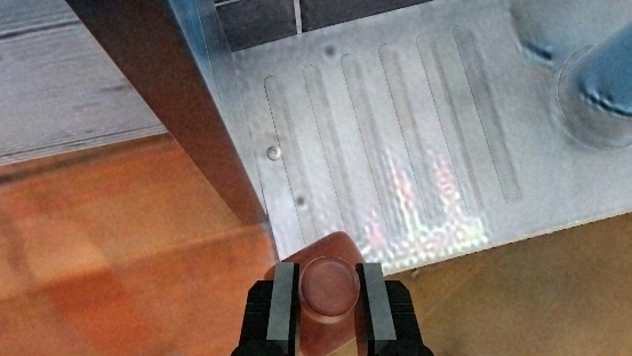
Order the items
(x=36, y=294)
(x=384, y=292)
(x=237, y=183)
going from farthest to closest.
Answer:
(x=36, y=294), (x=237, y=183), (x=384, y=292)

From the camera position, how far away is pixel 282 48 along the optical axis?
30.8 centimetres

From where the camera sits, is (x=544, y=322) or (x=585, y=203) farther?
(x=544, y=322)

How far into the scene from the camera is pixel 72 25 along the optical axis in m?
0.18

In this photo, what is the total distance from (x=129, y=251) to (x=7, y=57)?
0.12 meters

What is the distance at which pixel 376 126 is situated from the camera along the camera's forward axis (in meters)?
0.30

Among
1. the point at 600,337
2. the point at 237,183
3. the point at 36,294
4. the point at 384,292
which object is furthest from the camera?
the point at 600,337

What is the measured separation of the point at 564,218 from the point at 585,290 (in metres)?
0.12

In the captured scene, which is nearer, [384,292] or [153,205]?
[384,292]

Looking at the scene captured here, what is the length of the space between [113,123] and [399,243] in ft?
0.43

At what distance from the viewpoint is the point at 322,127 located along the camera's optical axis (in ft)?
0.99

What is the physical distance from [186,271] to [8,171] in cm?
9.3

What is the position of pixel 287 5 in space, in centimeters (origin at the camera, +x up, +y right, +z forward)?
(7.2, -1.2, 27.8)

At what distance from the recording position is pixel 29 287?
0.941 ft

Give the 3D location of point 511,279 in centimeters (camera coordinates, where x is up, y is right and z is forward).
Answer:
(-6.0, 11.6, 39.1)

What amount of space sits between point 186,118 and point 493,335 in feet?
0.99

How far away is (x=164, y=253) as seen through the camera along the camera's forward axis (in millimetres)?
290

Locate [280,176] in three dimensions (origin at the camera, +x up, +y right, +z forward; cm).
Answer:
(0.1, -1.6, 29.7)

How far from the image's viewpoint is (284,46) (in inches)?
12.15

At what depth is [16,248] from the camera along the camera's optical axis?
11.42 inches

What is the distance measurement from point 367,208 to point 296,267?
0.389ft

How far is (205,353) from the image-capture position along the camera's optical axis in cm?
28.2

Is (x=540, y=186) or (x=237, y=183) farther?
(x=540, y=186)
